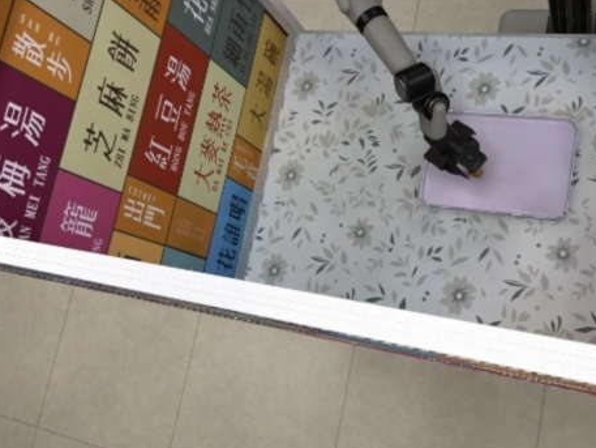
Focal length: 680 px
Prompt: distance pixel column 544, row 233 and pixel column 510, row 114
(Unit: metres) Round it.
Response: Approximately 0.3 m

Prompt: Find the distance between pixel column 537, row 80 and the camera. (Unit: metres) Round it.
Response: Approximately 1.4 m

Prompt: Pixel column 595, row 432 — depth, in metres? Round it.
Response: Approximately 1.9 m

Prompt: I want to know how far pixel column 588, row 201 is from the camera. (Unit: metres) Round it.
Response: Approximately 1.3 m

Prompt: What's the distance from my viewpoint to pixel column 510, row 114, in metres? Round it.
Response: Approximately 1.4 m

